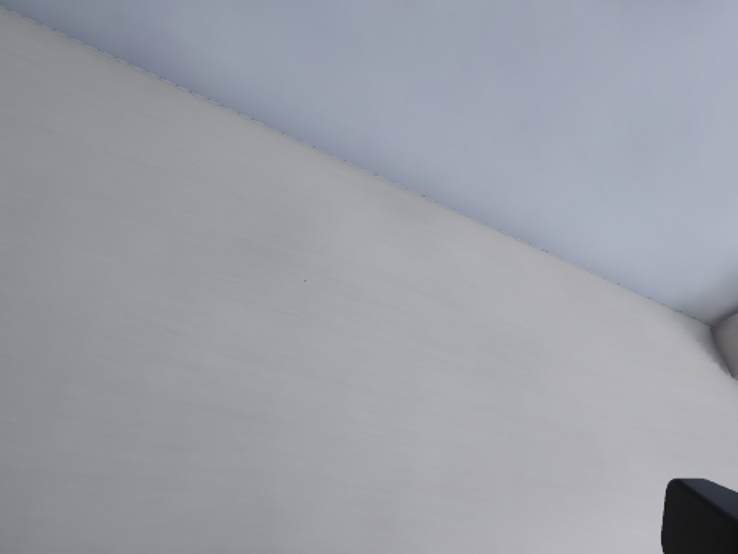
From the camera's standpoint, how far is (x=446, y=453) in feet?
1.439

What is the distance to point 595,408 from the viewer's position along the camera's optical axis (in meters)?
0.575

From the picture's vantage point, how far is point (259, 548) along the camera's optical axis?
32.6 centimetres

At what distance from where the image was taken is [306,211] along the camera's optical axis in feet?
1.640

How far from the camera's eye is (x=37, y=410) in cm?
30.3

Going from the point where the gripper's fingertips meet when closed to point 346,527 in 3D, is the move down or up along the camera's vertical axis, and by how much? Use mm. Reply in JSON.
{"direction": "down", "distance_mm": 120}

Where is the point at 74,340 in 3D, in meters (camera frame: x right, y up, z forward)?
(-0.163, -0.035, 0.333)

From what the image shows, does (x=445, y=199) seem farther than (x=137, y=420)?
Yes

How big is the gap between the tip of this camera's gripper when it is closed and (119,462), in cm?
27.2

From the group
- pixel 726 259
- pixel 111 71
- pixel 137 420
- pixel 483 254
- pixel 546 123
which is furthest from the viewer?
pixel 726 259

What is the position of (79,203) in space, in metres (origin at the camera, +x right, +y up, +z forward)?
(-0.184, 0.046, 0.383)

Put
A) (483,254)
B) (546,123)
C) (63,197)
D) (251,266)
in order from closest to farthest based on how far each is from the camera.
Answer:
(63,197) < (251,266) < (546,123) < (483,254)

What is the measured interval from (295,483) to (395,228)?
0.880 feet

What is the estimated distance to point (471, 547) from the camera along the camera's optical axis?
404mm

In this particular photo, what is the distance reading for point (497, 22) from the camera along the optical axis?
1.530 ft

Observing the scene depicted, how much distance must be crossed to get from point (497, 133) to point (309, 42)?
0.190 metres

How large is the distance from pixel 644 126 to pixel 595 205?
10.3 cm

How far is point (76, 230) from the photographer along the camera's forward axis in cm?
37.1

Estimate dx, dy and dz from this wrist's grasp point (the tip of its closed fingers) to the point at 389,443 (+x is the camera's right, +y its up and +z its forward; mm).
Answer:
(20, -84, 337)

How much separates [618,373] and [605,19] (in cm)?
35.4

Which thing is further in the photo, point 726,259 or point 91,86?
point 726,259

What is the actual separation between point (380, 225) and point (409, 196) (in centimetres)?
7.0

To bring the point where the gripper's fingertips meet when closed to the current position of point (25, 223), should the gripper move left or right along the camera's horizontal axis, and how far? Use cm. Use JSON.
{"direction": "left", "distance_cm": 19.7}

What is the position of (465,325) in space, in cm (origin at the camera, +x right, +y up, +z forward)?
(8.5, -4.3, 53.4)

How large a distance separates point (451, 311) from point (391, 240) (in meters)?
0.083

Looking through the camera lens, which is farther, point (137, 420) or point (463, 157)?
point (463, 157)

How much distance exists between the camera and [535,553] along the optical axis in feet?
1.421
